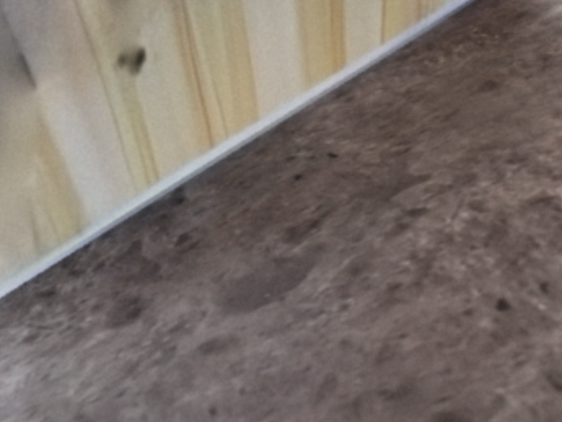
the spot at pixel (144, 140) observed depth:
21.4 inches
lens-to-spot at pixel (300, 98) distance:
24.9 inches
distance from the spot at pixel (300, 98) to the spot at pixel (176, 105):
5.0 inches
